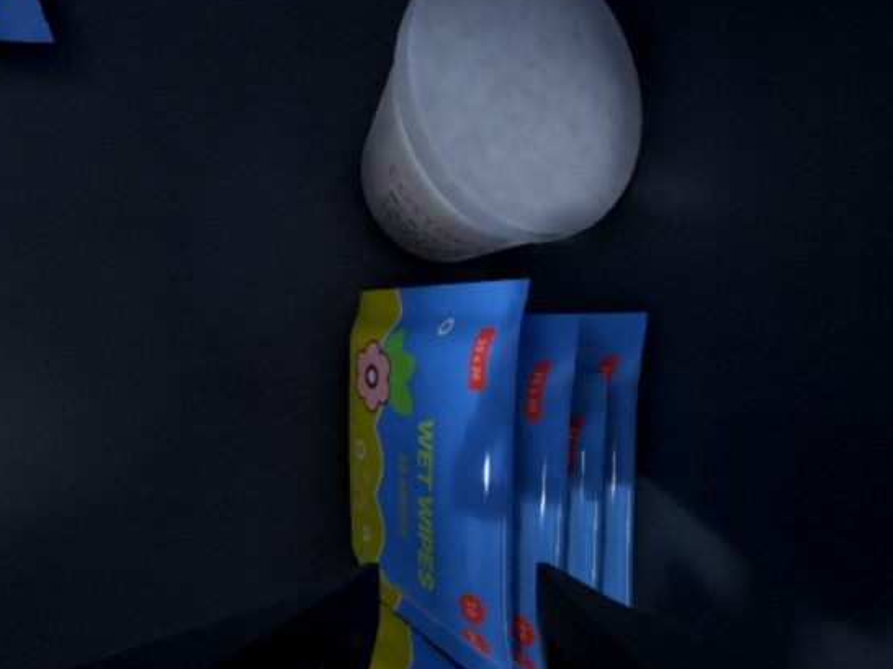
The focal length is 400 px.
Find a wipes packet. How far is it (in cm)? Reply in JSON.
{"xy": [426, 448], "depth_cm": 12.8}
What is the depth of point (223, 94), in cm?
14.4
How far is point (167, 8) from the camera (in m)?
0.136
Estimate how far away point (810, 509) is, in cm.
8.9
